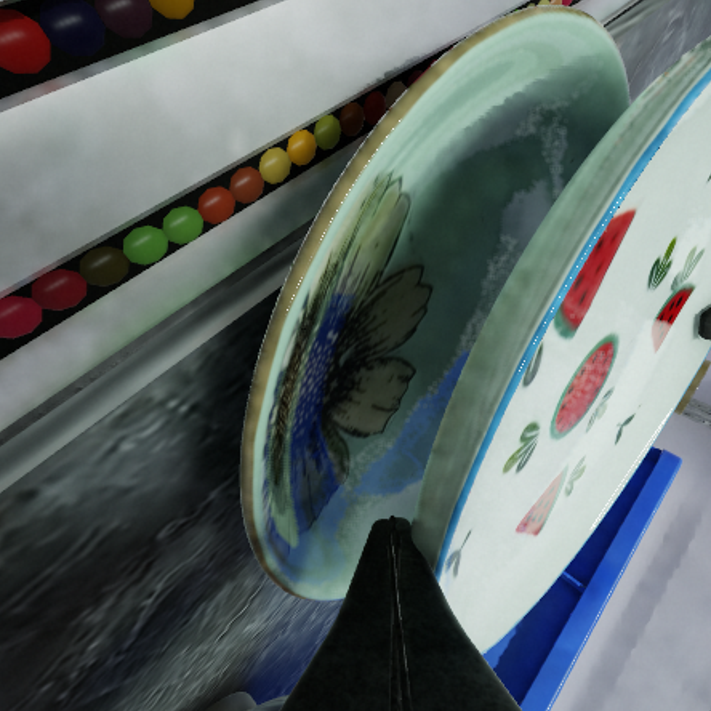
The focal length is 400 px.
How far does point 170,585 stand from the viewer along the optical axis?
0.117m

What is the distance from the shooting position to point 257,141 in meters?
0.080

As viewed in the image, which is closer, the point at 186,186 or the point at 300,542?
the point at 186,186

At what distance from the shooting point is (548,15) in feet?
0.256

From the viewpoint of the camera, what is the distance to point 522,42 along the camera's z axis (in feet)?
0.257

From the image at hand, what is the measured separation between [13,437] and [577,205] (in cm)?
11.1

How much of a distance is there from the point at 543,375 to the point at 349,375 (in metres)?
0.053

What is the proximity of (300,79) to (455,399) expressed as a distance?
7.1cm

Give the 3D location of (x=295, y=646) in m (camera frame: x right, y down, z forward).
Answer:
(-0.027, 0.136, 0.195)

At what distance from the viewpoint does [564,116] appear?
0.120 m

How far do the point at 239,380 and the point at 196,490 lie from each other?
0.106 feet

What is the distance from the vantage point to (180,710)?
15.0 centimetres

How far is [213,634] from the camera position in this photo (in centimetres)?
14.3

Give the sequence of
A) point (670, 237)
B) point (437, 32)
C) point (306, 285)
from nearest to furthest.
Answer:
point (306, 285), point (437, 32), point (670, 237)

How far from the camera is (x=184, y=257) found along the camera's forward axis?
8.1 centimetres

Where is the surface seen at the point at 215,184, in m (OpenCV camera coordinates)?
(-0.027, -0.034, 0.080)
